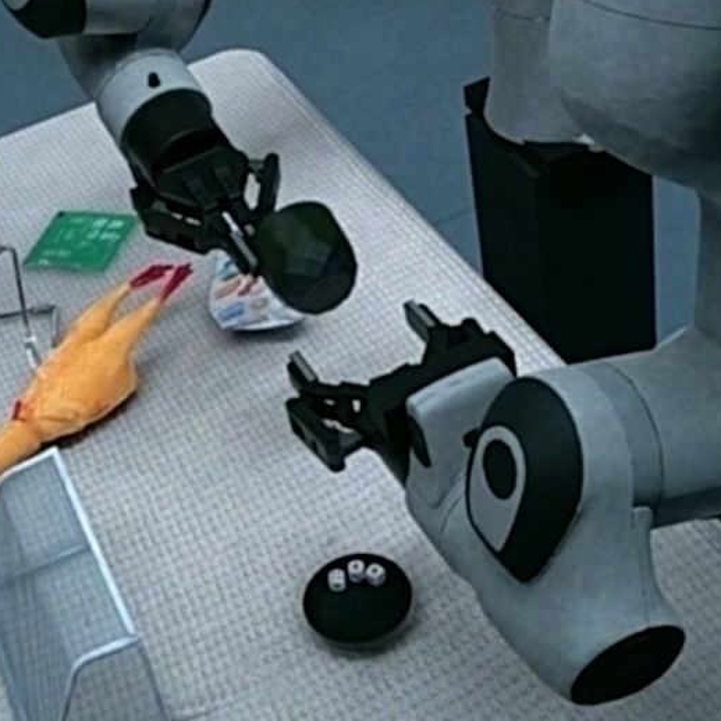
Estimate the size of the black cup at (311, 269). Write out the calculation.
Physical size ≈ 8.9 cm
Opposite edges: (275, 210), (335, 308)
Apparent size = √((335 - 275)² + (308 - 210)²) = 115 px
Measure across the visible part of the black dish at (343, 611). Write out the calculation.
Physical size ≈ 8.2 cm
Opposite edges: (306, 619), (410, 585)
Apparent size = √((410 - 306)² + (619 - 585)²) = 109 px
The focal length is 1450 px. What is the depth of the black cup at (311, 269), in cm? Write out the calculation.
Distance = focal length · physical size / apparent size = 1450 · 8.9 / 115 = 112.2 cm
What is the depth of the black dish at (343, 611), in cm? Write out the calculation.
Distance = focal length · physical size / apparent size = 1450 · 8.2 / 109 = 109.1 cm
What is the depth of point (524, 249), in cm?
155.2
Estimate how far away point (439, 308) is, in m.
1.328
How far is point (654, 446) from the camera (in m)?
0.748
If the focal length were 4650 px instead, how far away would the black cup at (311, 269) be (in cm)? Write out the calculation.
Distance = focal length · physical size / apparent size = 4650 · 8.9 / 115 = 359.9 cm
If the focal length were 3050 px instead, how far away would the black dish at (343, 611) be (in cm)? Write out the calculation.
Distance = focal length · physical size / apparent size = 3050 · 8.2 / 109 = 229.4 cm
